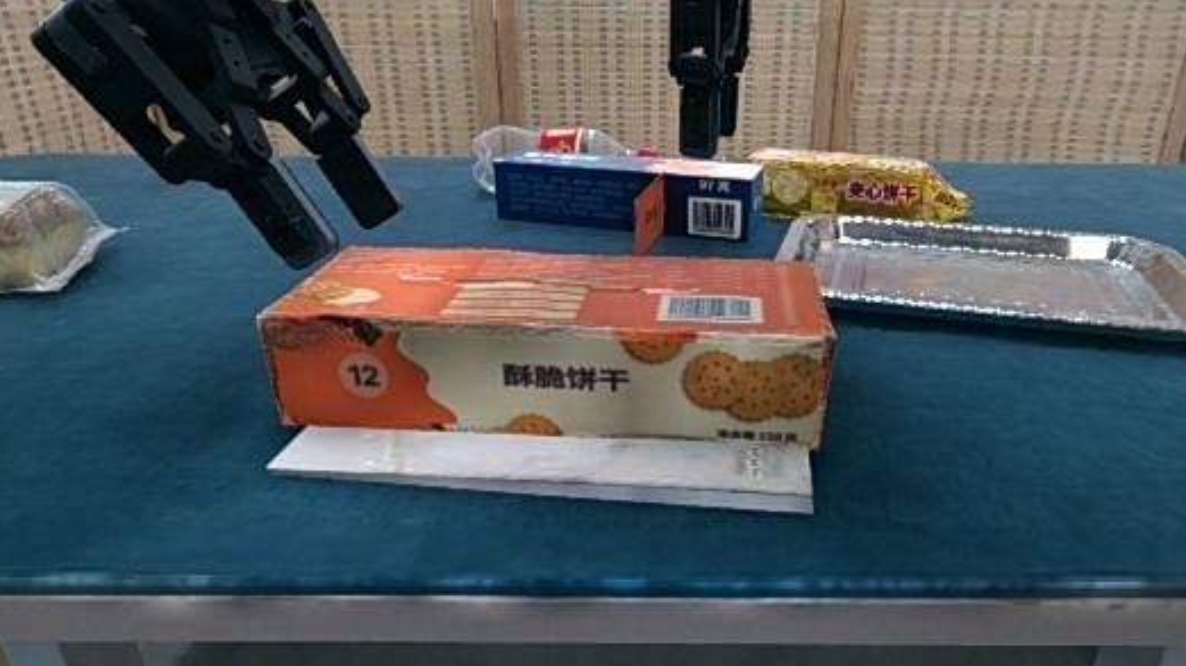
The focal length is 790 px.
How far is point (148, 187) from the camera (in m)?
0.739
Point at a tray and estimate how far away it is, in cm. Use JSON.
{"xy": [1091, 282], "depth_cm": 51.5}
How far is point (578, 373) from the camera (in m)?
0.310
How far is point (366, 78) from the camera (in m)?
1.145
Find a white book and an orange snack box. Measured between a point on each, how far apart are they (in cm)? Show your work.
White book: pixel (510, 467), depth ≈ 30.1 cm
Orange snack box: pixel (607, 319), depth ≈ 30.8 cm
Gap in the image plane ≈ 6.7 cm
Depth gap = 30.8 − 30.1 = 0.7 cm
Total distance = √(gap in the image plane² + depth gap²) = √(6.7² + 0.7²) = 6.7 cm
